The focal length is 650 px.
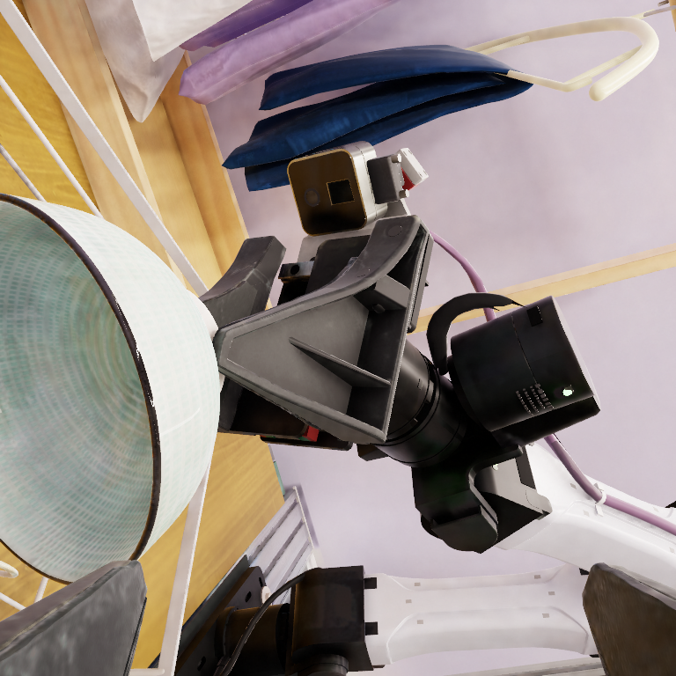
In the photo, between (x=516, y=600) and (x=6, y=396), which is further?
(x=516, y=600)

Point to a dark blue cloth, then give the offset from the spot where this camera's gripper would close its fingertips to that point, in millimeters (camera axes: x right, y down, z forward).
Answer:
(403, 104), offset (55, -256, 481)

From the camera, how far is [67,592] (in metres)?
0.099

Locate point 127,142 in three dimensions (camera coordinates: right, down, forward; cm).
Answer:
(-19.4, -18.0, 59.6)

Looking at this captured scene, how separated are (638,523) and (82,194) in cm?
44.8

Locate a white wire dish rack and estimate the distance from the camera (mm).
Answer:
[154, 221], 475 mm

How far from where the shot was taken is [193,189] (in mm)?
821

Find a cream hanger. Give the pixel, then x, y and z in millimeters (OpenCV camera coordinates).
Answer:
(609,85), at (173, -160, 413)

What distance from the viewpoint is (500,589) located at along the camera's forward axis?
1.779ft

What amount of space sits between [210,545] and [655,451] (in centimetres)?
54.4

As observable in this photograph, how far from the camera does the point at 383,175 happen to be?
1.077 ft

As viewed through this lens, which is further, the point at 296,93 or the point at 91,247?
the point at 296,93

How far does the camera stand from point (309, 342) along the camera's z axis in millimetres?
245

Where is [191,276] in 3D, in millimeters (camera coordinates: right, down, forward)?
(-115, -48, 511)

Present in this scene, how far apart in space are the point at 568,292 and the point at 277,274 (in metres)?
0.394

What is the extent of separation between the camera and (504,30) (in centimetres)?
77.4

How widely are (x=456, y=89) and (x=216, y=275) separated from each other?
38.2 cm

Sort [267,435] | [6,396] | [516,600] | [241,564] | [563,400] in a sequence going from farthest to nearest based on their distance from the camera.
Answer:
[241,564] → [516,600] → [563,400] → [267,435] → [6,396]

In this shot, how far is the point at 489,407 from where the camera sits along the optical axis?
33.5 centimetres

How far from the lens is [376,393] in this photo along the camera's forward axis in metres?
0.260
